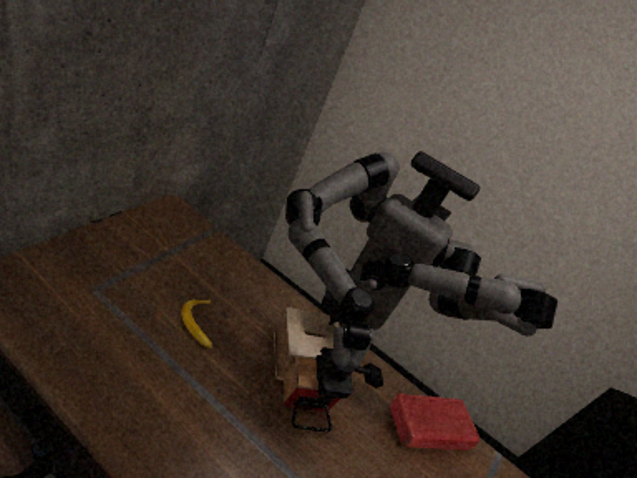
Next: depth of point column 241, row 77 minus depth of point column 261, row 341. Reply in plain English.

Looks like 29 centimeters.

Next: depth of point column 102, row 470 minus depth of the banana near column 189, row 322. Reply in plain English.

Looks like -30 centimeters.

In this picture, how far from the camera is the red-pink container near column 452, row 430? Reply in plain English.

About 120 centimeters from the camera.

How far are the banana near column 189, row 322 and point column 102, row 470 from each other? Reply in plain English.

Just about 39 centimeters.

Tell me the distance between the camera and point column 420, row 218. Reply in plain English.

That's 125 centimeters.

